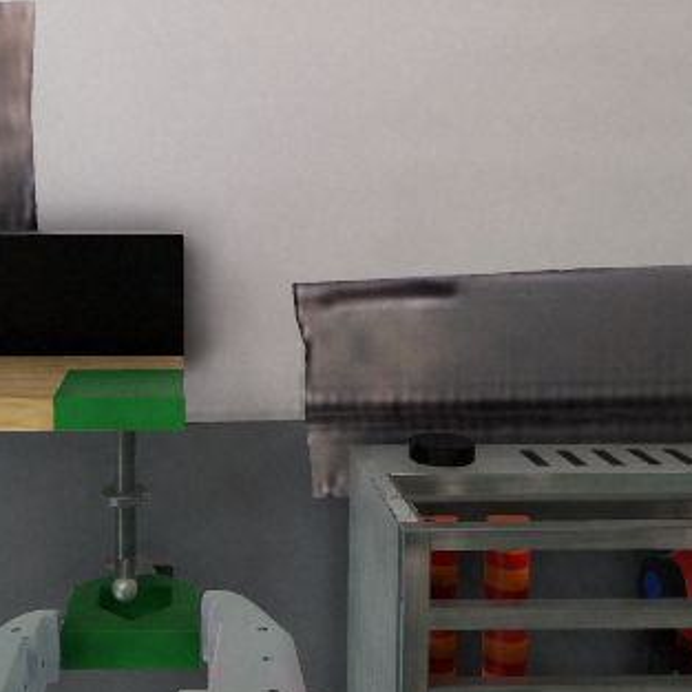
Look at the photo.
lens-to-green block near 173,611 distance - 183 millimetres
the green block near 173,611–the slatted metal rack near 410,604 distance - 42 millimetres
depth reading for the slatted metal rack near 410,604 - 184 millimetres
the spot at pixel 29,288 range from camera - 206 millimetres
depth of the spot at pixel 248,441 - 233 millimetres
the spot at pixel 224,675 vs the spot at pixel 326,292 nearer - the spot at pixel 224,675
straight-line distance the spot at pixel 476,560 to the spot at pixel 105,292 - 107 millimetres
